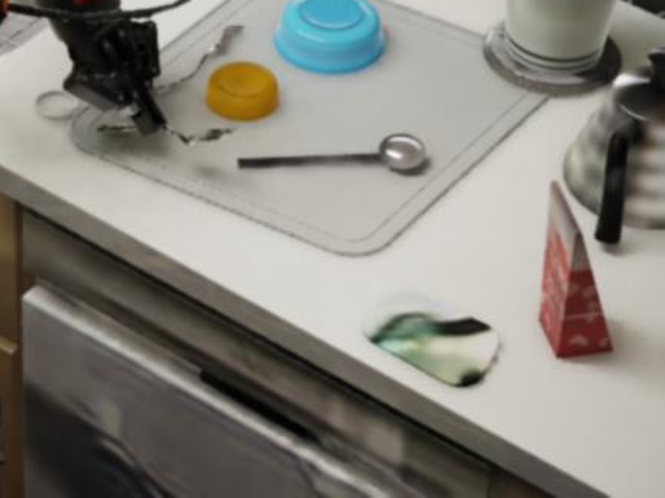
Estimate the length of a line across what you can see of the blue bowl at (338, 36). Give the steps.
Actual size: about 11.5 cm
Opposite edges: (280, 19), (385, 45)
Size in the image = sqrt((385 - 280)^2 + (45 - 19)^2) = 108 px
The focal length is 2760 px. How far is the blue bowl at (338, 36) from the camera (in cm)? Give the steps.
Distance = focal length * actual size / size in the image = 2760 * 11.5 / 108 = 293.9 cm
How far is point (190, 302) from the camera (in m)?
2.657
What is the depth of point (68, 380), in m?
2.843
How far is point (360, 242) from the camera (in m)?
2.659
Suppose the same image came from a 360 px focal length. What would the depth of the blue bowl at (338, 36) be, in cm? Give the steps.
Distance = focal length * actual size / size in the image = 360 * 11.5 / 108 = 38.3 cm
